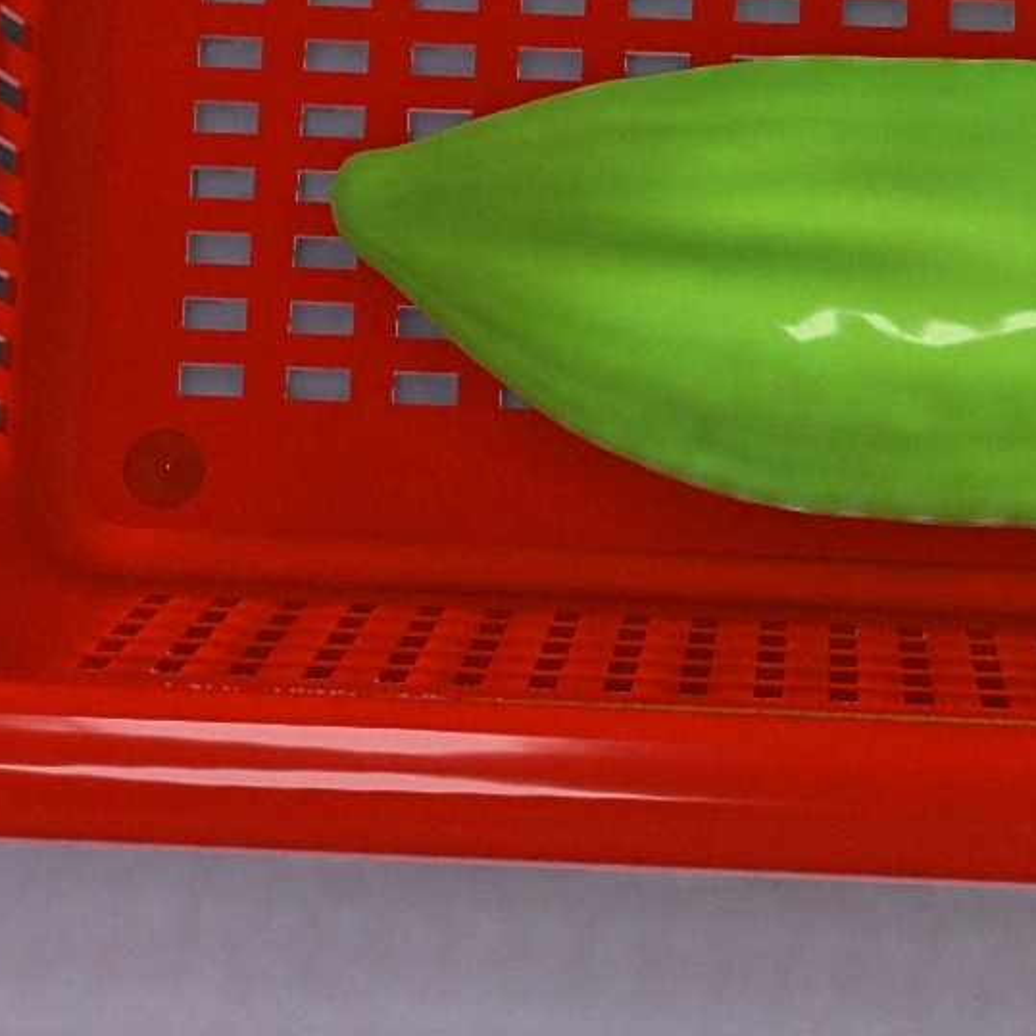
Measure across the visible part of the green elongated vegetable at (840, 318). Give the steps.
True span ≈ 4.9 cm
Endpoints: (840, 55), (840, 516)
Span in pixels = 516 − 55 = 461 px
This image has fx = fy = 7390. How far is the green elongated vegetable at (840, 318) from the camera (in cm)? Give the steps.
Distance = focal length × true span ÷ span in pixels = 7390 × 4.9 ÷ 461 = 78.5 cm
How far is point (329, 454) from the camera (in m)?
0.81
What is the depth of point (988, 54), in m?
0.82
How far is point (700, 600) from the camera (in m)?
0.81
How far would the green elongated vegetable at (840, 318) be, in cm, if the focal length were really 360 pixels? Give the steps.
Distance = focal length × true span ÷ span in pixels = 360 × 4.9 ÷ 461 = 3.8 cm
